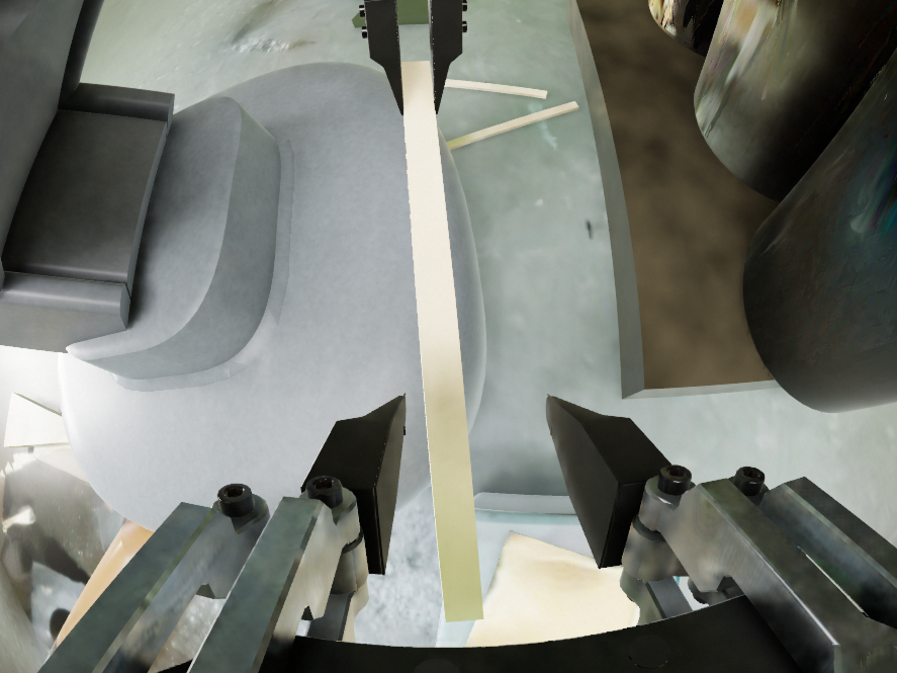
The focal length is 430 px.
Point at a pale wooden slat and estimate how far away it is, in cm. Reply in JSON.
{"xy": [448, 416], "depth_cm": 14.9}
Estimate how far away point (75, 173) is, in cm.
23.3
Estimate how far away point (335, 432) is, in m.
0.08
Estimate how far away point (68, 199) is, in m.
0.23
